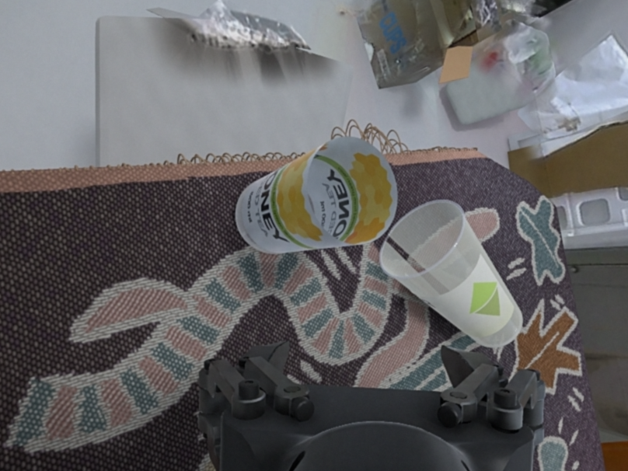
how far between the white bag at <579, 105> and the honey tea container at <305, 193>
a) 1476 millimeters
b) 1025 millimeters
a
Judging by depth only, is the point at <444, 187> nearer to the viewer than the point at <486, 29>?
a) Yes
b) No
a
What's the camera depth reading for the translucent container at <478, 302>?
a) 120 millimeters
b) 560 millimeters
c) 335 millimeters
d) 201 millimeters
c
